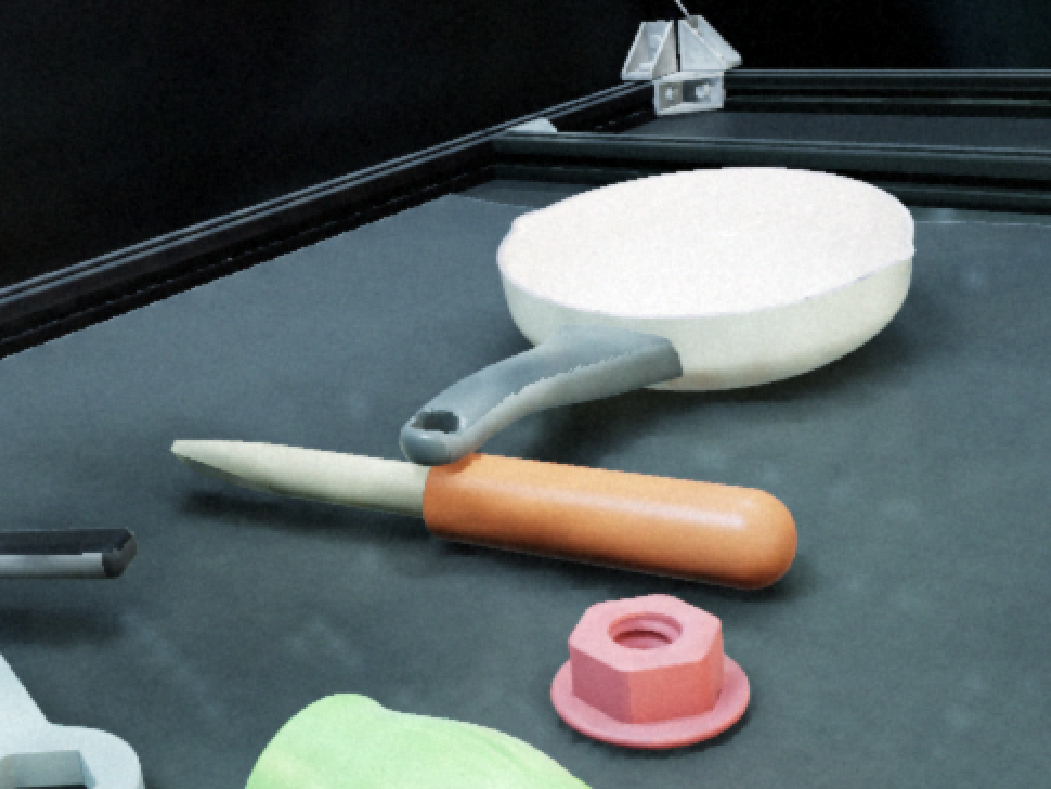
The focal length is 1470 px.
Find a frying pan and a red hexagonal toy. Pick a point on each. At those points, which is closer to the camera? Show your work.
Frying pan: at (640, 298), depth ≈ 46.5 cm
Red hexagonal toy: at (653, 655), depth ≈ 24.8 cm
Comparison: 24.8 < 46.5
Closer to the camera: red hexagonal toy
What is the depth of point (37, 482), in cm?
39.6
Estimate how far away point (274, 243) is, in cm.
60.1
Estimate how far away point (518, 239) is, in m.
0.455
